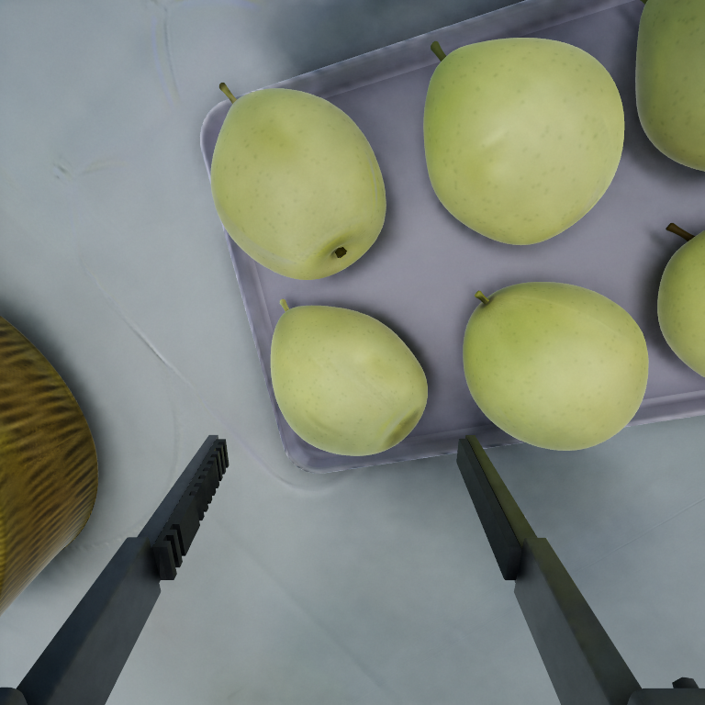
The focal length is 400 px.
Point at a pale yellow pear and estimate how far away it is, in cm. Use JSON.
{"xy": [292, 206], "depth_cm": 15.3}
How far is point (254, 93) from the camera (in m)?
0.168
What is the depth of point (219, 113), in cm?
21.1
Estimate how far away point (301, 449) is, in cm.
25.6
